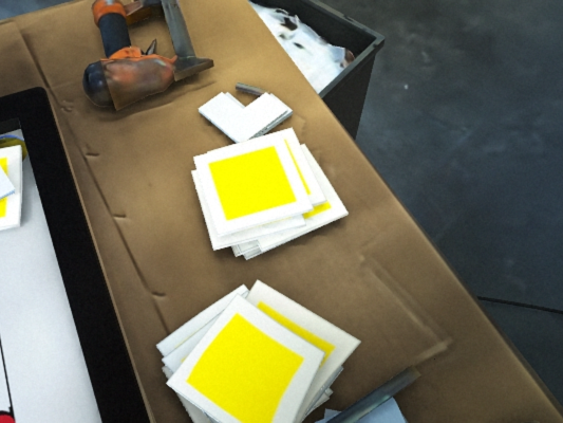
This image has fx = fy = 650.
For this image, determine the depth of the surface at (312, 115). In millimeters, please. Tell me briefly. The surface at (312, 115) sits about 789 mm away.
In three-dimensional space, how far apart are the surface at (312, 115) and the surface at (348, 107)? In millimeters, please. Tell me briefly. Roughly 487 mm.
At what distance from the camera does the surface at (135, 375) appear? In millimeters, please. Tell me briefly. 547 mm from the camera.
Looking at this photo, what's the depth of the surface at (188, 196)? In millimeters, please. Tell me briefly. Approximately 722 mm.
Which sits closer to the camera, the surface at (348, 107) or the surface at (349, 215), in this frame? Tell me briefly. Looks like the surface at (349, 215).
